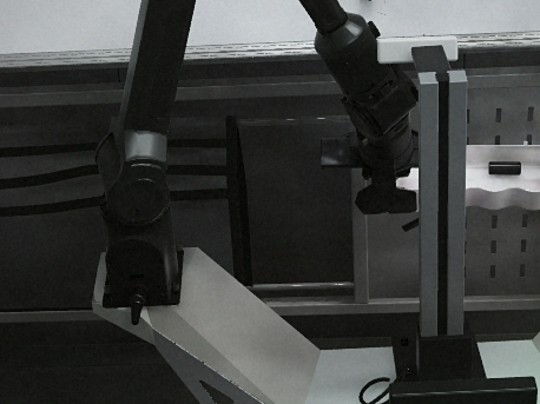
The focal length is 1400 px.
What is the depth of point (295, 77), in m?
1.746
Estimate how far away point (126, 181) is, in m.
1.359
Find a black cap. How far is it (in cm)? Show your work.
Pixel: (494, 167)
Edges: (488, 168), (521, 168)
Span in the image = 521 - 488 = 33 px
Real span ≈ 3.7 cm
Distance = focal length * real span / span in the image = 1400 * 3.7 / 33 = 157.0 cm
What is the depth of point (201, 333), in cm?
140.9
